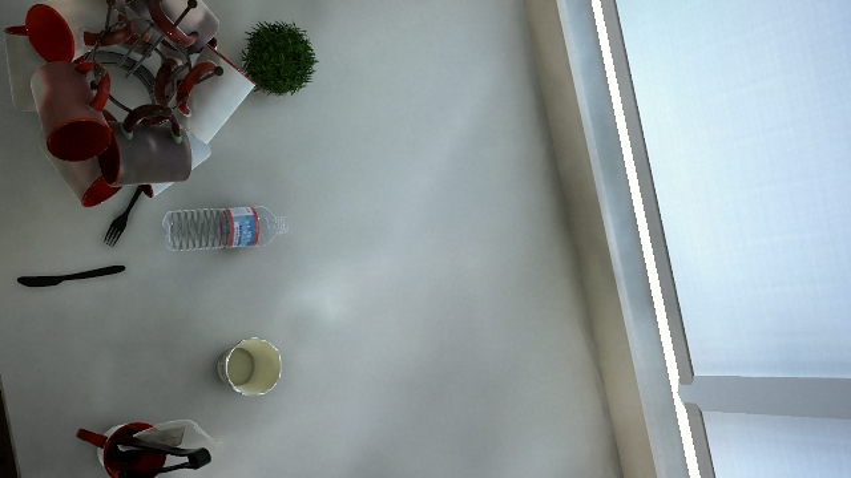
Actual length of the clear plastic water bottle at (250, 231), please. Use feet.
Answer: about 0.7 feet
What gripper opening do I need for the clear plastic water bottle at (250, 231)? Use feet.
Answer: about 0.2 feet
